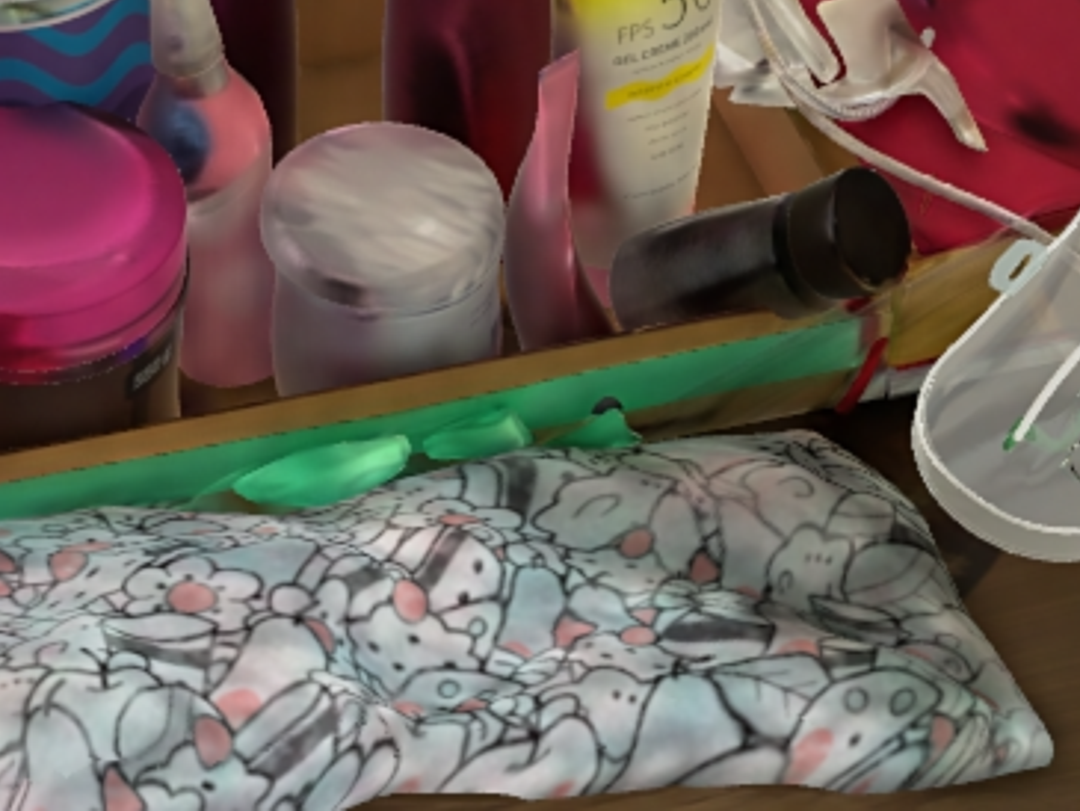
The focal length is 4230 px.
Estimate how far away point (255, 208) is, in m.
1.317
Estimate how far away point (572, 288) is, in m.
1.300
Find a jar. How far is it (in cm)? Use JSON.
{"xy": [45, 291], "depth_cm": 124.0}
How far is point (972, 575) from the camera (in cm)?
130.8
